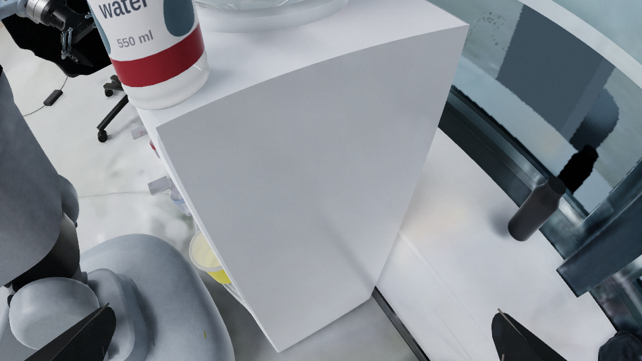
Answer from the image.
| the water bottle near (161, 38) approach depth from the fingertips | 122 millimeters |
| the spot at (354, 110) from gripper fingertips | 249 millimeters |
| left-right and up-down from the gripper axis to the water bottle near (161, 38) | Left 82 millimeters; up 74 millimeters |
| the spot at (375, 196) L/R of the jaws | Right |
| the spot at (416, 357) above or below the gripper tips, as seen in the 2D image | Below |
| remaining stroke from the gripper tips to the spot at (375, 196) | 362 millimeters |
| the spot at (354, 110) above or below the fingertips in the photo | Above |
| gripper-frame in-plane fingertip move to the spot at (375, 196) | Right 86 millimeters; down 121 millimeters |
